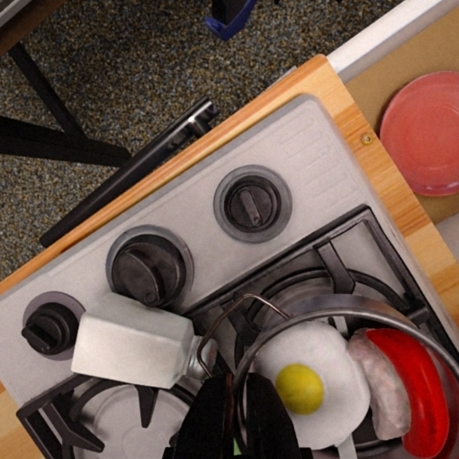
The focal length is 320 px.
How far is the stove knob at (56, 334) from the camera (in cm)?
21.5
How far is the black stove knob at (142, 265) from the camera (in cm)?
20.1
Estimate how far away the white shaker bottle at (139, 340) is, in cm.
17.1
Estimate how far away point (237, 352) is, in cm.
19.9
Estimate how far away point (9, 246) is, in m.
0.820
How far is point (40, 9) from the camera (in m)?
0.224
